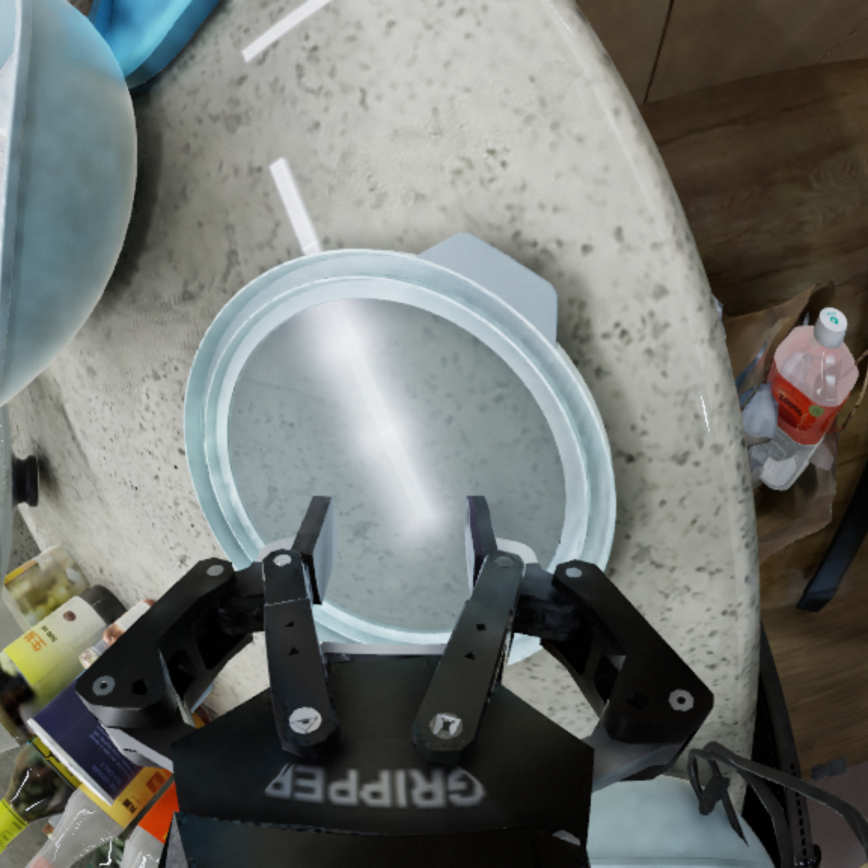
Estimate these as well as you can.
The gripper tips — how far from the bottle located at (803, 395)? The separation between the fingertips and the bottle located at (803, 395) measures 16.9 inches.
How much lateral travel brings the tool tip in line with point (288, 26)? The off-center distance of point (288, 26) from the gripper centerline is 1.8 inches to the left.
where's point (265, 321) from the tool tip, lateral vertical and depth Measured from the fingertips in the gripper frame, point (265, 321) lies 2.2 inches to the left, 2.7 inches up and 1.2 inches forward.
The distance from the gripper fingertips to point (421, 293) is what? From the end effector fingertips to point (421, 293) it is 3.2 inches.
